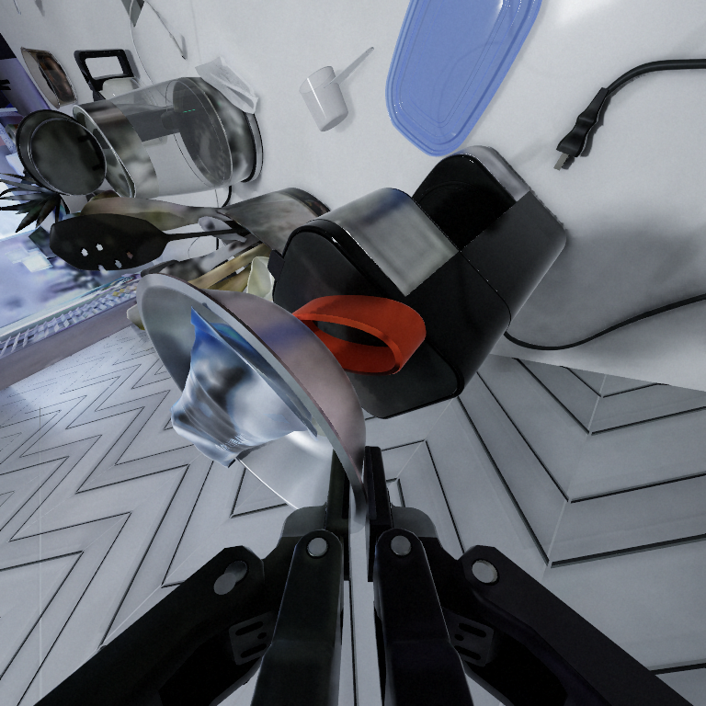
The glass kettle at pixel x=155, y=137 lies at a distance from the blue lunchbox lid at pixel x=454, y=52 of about 40.3cm.
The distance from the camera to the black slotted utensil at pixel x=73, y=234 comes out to 37.0cm.
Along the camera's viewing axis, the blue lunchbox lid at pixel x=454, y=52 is 28.6cm out.
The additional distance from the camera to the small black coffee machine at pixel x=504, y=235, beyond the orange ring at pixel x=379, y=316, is 9.0cm.
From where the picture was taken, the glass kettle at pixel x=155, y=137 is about 42.4cm away.
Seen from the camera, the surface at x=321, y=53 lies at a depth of 37.5cm.
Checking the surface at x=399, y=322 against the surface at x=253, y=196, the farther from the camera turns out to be the surface at x=253, y=196.
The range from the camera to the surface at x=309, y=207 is 49.3cm.
